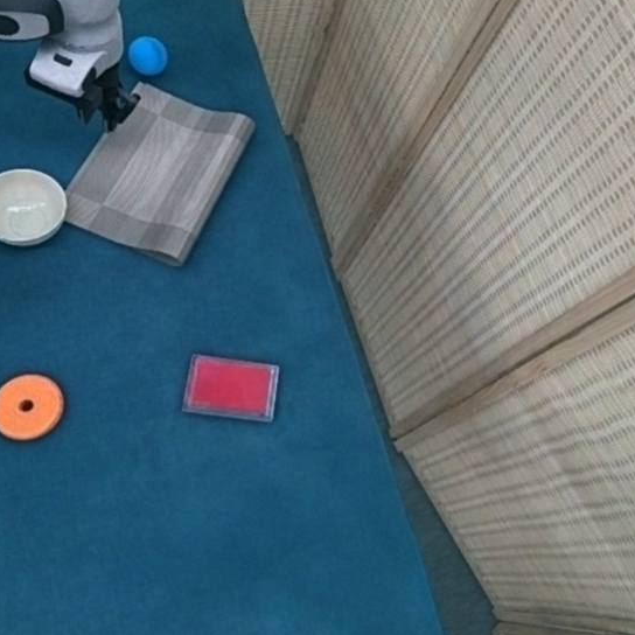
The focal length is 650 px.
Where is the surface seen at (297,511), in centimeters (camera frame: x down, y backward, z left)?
(27.7, -96.4, 2.8)

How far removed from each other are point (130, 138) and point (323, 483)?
0.647m

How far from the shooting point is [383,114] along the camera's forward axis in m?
1.424

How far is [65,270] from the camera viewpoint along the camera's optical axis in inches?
39.89

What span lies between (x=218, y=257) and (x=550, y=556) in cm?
89.4

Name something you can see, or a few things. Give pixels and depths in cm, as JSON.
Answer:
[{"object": "orange disc", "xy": [6, 410], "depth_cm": 91.9}, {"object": "cream bowl", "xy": [40, 202], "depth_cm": 102.8}, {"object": "checked placemat", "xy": [121, 186], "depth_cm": 107.3}, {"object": "blue ball", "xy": [151, 53], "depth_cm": 111.0}]

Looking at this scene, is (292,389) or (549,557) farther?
(549,557)

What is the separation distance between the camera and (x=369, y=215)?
158.9 cm

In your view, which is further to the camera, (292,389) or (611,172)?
(292,389)

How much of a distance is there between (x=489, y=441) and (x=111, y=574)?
766 millimetres

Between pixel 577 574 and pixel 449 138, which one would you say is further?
pixel 577 574

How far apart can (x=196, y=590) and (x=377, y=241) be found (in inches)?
36.58

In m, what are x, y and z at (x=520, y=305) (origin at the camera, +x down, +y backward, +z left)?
(-0.021, -1.088, -0.345)

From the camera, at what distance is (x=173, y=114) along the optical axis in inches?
44.84

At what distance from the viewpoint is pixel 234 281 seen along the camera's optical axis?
3.485 feet

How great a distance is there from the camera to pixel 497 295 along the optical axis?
3.757ft

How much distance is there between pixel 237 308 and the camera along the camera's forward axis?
104.8 centimetres

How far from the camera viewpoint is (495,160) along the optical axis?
1061mm
